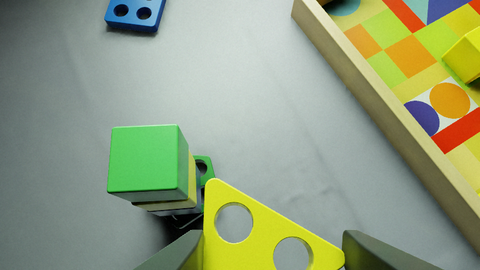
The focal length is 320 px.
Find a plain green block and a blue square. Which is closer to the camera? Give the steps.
Plain green block: at (154, 175), depth ≈ 13.1 cm
Blue square: at (152, 7), depth ≈ 26.8 cm
Comparison: 13.1 < 26.8
Closer to the camera: plain green block
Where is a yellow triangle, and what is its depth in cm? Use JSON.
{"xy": [269, 230], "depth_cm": 10.2}
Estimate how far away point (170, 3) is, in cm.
28.1
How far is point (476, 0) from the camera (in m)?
0.271
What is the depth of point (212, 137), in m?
0.240
